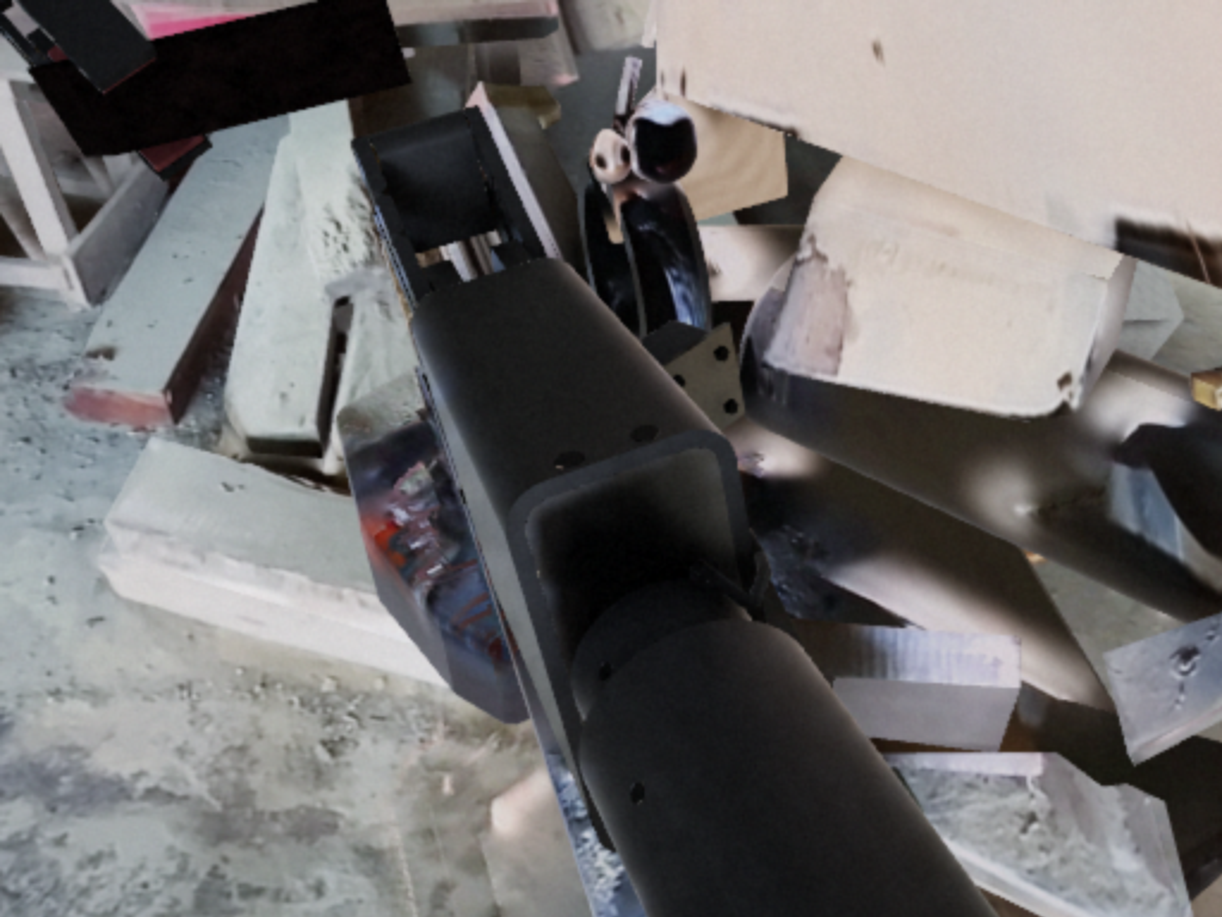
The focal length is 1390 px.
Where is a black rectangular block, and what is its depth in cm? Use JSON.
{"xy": [342, 63], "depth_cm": 50.8}
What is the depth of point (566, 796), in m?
0.531
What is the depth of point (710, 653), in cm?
23.6
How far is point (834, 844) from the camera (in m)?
0.199
